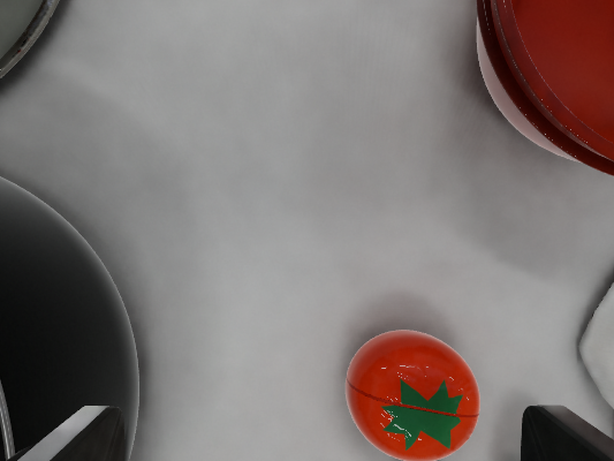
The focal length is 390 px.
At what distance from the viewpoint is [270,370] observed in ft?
0.685

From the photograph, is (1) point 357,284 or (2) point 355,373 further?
(1) point 357,284

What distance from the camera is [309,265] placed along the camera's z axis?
211mm

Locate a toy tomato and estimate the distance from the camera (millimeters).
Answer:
[441,403], 165 millimeters

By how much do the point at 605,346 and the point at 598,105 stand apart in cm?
12.4

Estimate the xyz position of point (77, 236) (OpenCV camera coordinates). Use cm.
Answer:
(-11.0, 0.3, 18.3)

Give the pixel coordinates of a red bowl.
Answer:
(495,61)

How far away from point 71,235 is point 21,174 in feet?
0.222

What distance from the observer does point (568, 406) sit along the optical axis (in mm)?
211

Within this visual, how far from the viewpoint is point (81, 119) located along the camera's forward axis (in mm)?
212

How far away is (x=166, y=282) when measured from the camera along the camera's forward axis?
0.209 m

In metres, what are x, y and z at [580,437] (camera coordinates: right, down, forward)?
(0.047, 0.035, 0.067)

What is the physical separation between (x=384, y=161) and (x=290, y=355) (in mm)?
117

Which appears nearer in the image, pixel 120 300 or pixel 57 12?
pixel 120 300

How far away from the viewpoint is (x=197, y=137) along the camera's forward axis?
0.698ft

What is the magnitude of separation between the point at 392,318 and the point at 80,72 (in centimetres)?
22.0

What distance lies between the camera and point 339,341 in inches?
8.27

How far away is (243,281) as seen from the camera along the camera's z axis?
210 mm
